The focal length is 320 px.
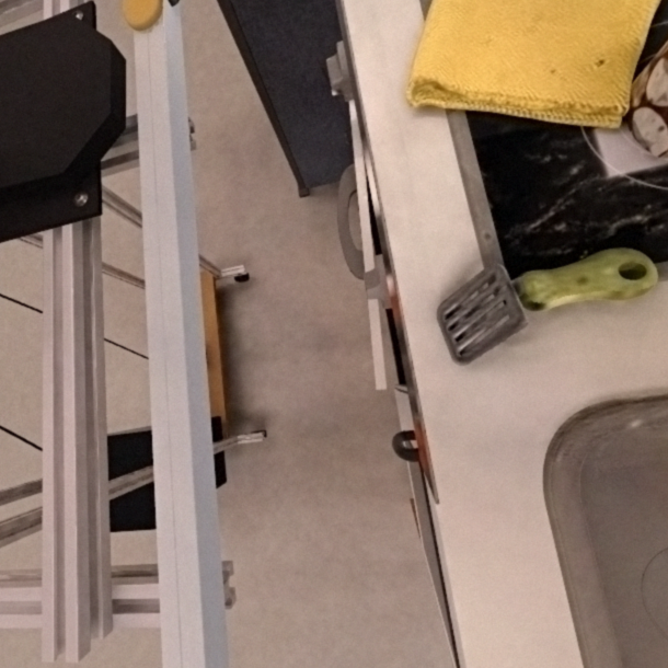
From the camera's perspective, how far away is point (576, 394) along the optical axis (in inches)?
6.35

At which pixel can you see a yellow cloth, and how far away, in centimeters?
(522,26), 17.6 centimeters

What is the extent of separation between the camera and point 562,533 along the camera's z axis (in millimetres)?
150

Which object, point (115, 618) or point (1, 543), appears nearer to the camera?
point (115, 618)

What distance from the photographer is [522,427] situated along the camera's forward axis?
0.531 feet

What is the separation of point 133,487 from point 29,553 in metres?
0.89

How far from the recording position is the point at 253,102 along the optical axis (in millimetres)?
1015

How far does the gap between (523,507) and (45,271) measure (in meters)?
0.27

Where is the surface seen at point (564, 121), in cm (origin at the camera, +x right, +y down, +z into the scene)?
(11.4, -10.7, 17.3)

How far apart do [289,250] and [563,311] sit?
0.83 metres

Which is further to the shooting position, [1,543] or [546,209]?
[1,543]

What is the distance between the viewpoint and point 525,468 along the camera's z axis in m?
0.16

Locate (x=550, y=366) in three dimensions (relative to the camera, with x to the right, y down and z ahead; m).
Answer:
(0.103, 0.016, 0.164)

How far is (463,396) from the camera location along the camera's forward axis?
0.548 feet

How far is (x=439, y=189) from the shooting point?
0.605ft

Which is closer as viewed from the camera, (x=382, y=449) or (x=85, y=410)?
(x=85, y=410)

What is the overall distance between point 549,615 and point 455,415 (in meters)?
0.09

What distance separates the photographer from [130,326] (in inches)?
37.76
